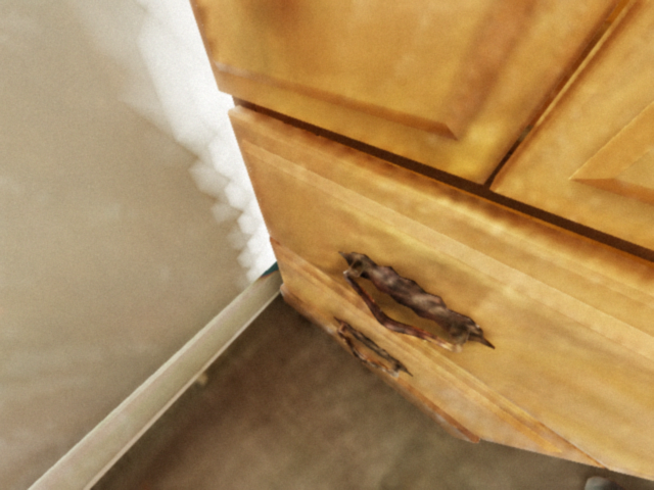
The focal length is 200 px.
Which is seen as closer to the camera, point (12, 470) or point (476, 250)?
point (476, 250)

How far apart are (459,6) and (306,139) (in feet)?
0.291

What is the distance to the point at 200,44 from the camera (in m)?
0.159

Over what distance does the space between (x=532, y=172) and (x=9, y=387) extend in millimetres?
375

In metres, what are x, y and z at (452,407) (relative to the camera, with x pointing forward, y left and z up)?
(0.234, -0.143, -0.187)

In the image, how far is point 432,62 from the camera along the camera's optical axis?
63mm

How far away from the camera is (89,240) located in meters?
0.164

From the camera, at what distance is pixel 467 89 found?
0.204 ft

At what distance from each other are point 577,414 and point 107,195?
34.7cm

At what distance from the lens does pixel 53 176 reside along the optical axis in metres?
0.133

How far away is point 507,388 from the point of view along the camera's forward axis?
0.145 metres

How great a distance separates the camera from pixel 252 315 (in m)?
0.431

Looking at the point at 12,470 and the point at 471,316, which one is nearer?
the point at 471,316

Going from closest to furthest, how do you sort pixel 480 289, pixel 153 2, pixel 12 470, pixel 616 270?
1. pixel 616 270
2. pixel 480 289
3. pixel 153 2
4. pixel 12 470

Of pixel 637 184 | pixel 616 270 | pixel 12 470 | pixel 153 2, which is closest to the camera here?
pixel 637 184

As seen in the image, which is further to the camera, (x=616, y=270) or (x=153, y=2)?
(x=153, y=2)

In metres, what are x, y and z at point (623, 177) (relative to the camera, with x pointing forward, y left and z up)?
(0.054, -0.079, 0.018)

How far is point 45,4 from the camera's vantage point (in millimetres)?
104

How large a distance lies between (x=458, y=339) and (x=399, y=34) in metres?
0.147

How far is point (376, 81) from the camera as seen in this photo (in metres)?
0.075

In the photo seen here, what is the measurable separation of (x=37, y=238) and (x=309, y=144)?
198mm

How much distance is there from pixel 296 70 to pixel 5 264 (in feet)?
0.734

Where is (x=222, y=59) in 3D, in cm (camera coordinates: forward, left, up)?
(11.2, 5.7, 10.2)
